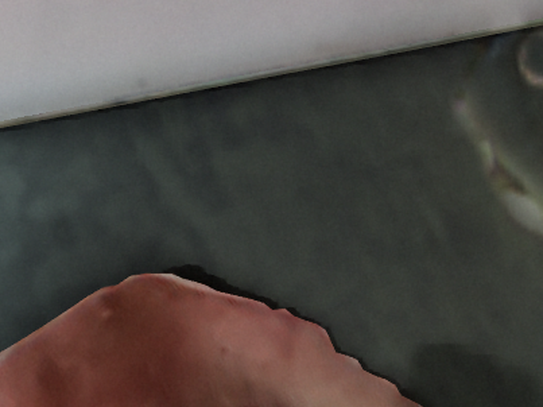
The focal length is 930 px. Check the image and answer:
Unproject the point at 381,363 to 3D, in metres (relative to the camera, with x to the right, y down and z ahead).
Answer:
(0.029, 0.042, 0.249)

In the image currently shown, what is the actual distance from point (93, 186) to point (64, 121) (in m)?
0.019

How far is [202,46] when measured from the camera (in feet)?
0.762

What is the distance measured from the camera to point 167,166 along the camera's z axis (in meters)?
0.245

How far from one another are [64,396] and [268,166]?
0.077 metres

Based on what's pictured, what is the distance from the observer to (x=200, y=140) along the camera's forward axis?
0.244m

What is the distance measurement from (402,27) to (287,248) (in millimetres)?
65

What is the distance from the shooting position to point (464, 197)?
24.6 centimetres

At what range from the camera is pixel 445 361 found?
0.249 m

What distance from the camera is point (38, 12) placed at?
231 millimetres

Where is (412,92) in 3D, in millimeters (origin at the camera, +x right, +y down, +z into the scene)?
(37, -29, 244)

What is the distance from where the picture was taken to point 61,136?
0.244m

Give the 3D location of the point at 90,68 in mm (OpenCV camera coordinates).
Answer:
(-46, -34, 232)

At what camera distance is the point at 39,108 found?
9.16 inches

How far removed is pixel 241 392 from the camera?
0.242 metres

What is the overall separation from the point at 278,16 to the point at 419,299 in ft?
0.273
